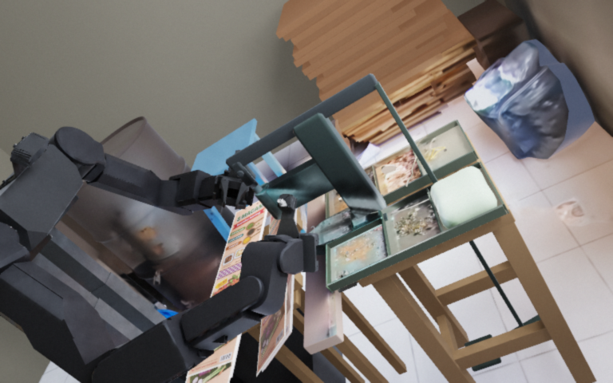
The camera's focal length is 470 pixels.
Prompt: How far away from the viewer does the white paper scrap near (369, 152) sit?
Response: 8.4 feet

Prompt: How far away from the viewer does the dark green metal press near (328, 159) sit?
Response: 3.1 feet

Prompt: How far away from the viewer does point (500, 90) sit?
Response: 6.5 feet

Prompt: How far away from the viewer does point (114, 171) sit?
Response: 4.2 feet

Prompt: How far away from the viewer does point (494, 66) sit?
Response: 6.7 feet

